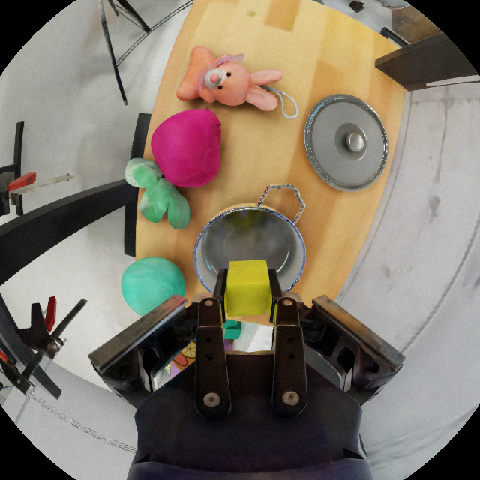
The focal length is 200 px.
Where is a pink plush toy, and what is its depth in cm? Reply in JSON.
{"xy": [182, 134], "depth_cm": 11.7}
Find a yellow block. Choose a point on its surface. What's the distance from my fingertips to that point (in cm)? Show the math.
Where the fingertips would meet: pixel (246, 277), depth ≈ 14.9 cm
Yellow block: pixel (251, 279), depth ≈ 12.5 cm
Ahead = object depth − fingertip depth = 12.5 − 14.9 = -2.4 cm
Right of the fingertips ≈ 0.2 cm
Down from the fingertips ≈ -0.3 cm
Distance = √(ahead² + right² + down²) = √((-2.4)² + 0.2² + (-0.3)²) = 2.4 cm
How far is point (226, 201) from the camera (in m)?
0.183
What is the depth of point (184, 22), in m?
0.107
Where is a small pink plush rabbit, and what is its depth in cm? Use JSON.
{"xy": [242, 88], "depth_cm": 12.1}
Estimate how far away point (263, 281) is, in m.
0.122
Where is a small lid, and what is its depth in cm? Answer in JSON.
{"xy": [342, 162], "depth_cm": 16.2}
